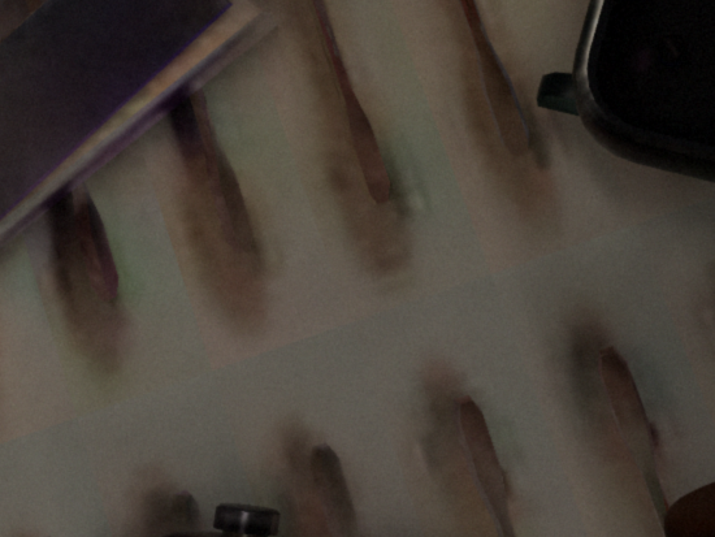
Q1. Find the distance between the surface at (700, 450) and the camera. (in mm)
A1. around 120 millimeters

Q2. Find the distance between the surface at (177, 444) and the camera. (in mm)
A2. around 132 millimeters

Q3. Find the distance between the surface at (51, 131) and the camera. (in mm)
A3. around 136 millimeters

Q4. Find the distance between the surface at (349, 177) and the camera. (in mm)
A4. around 133 millimeters

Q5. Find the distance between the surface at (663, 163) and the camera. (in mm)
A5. around 118 millimeters

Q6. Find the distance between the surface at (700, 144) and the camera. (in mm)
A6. around 116 millimeters

